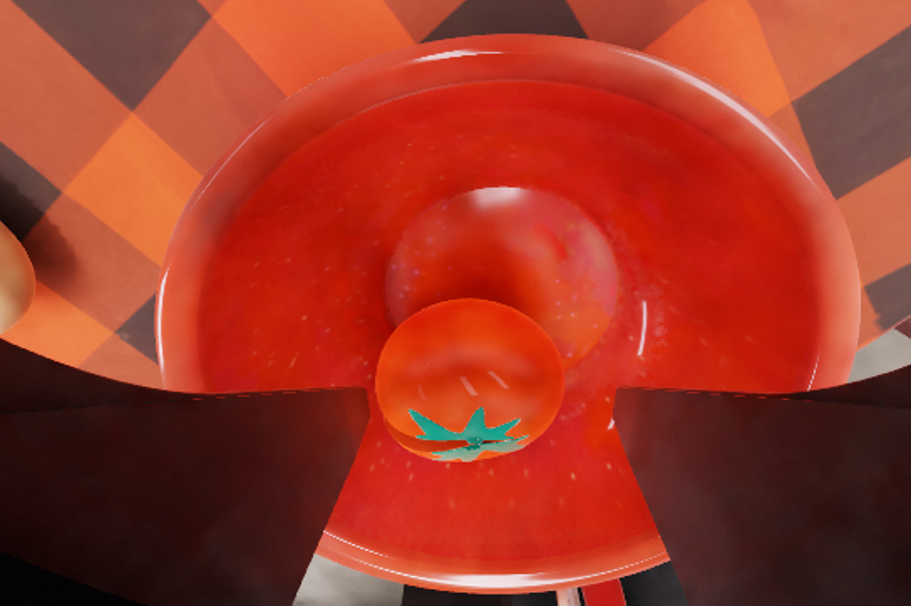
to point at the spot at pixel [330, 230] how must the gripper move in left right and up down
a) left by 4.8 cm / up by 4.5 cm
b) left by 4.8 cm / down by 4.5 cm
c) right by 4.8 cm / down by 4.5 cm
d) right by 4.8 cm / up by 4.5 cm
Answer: a
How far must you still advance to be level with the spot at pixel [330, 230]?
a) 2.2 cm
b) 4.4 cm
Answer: a
